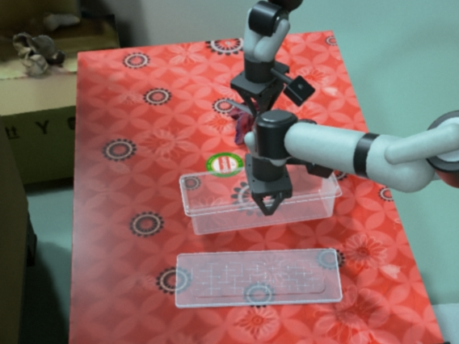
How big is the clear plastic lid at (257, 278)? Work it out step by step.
Real size ≈ 28.9 cm
Endpoints: (176, 281), (339, 275)
Apparent size = √((339 − 176)² + (281 − 275)²) = 163 px
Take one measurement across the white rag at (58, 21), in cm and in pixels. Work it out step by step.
Real size ≈ 12.6 cm
Endpoints: (43, 21), (80, 21)
Apparent size = 80 − 43 = 37 px
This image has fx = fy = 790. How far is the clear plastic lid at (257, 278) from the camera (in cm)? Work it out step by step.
Depth = focal length × real size / apparent size = 790 × 28.9 / 163 = 140.1 cm
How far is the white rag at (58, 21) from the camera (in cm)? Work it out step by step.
Depth = focal length × real size / apparent size = 790 × 12.6 / 37 = 269.0 cm
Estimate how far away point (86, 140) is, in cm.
165.1
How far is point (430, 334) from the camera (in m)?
1.310
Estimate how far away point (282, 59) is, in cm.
184.2
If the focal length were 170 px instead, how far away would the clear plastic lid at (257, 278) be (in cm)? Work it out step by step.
Depth = focal length × real size / apparent size = 170 × 28.9 / 163 = 30.1 cm
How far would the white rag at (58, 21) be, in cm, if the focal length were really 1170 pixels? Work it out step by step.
Depth = focal length × real size / apparent size = 1170 × 12.6 / 37 = 398.4 cm
